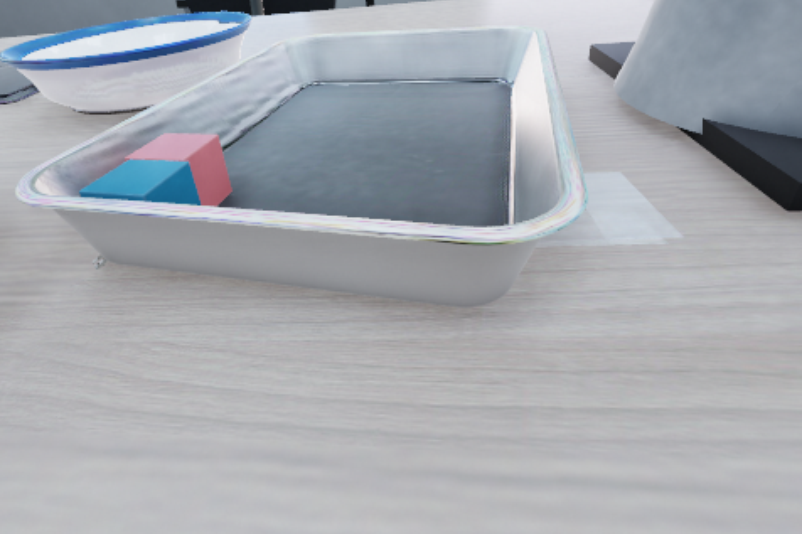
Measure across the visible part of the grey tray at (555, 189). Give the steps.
Physical span: about 12.9 cm
Edge pixels: (15, 188), (581, 161)
Apparent span = sqrt((581 - 15)^2 + (188 - 161)^2) = 567 px
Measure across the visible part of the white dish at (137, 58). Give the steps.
Physical span: about 11.1 cm
Edge pixels: (33, 82), (240, 48)
Apparent span = sqrt((240 - 33)^2 + (82 - 48)^2) = 210 px
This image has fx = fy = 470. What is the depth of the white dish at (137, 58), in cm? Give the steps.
Distance = focal length * physical span / apparent span = 470 * 11.1 / 210 = 24.8 cm
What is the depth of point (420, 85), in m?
0.245
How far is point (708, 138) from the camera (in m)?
0.155
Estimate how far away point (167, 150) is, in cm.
13.9
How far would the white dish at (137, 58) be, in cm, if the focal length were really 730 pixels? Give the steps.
Distance = focal length * physical span / apparent span = 730 * 11.1 / 210 = 38.6 cm
